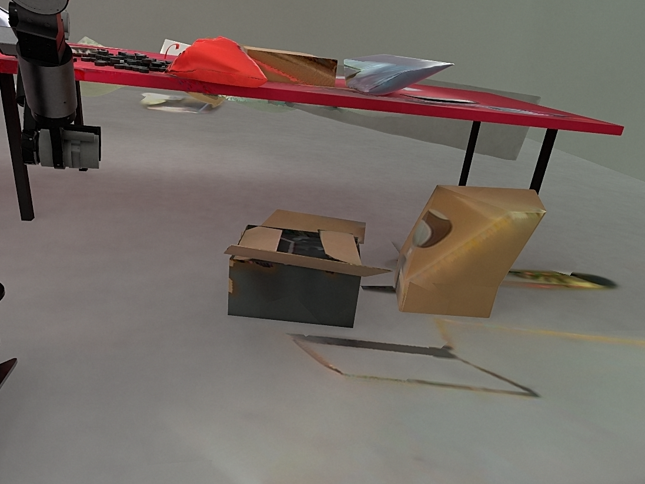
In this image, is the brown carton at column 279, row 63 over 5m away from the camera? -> No.
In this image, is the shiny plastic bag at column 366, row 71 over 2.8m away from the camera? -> No.
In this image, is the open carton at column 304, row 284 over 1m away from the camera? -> Yes.
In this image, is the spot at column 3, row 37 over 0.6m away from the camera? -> Yes.
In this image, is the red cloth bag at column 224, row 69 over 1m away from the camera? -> Yes.
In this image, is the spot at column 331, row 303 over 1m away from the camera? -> Yes.
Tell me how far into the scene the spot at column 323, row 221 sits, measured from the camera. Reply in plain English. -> The depth is 1.94m.
